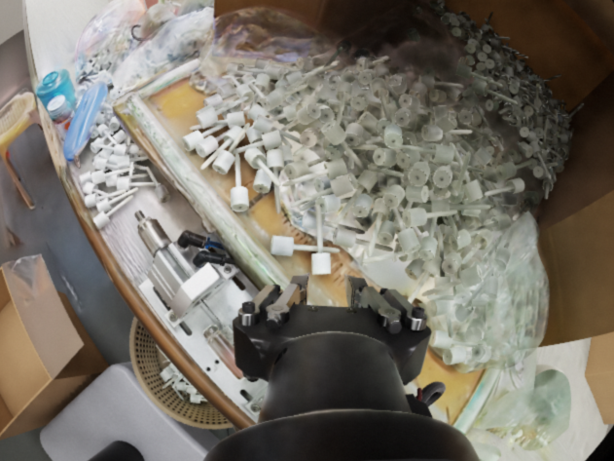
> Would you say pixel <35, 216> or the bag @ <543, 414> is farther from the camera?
pixel <35, 216>
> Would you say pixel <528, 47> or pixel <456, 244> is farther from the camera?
pixel <528, 47>
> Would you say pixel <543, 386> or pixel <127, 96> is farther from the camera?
pixel <543, 386>
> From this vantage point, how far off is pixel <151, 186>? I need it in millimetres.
386 mm
